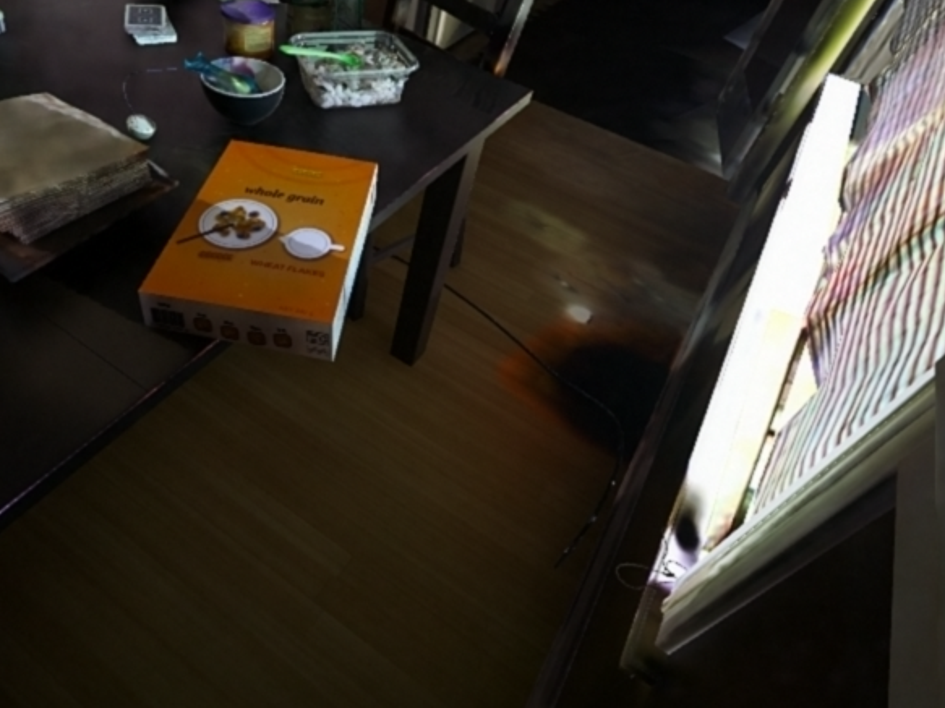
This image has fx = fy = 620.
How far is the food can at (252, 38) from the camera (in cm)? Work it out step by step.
Actual size: about 8.1 cm
Edge pixels: (224, 38), (273, 38)
Apparent size = 273 - 224 = 49 px
Depth = focal length * actual size / apparent size = 620 * 8.1 / 49 = 102.5 cm
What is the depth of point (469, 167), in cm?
118.5
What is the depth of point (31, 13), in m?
1.042
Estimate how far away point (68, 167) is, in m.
0.649
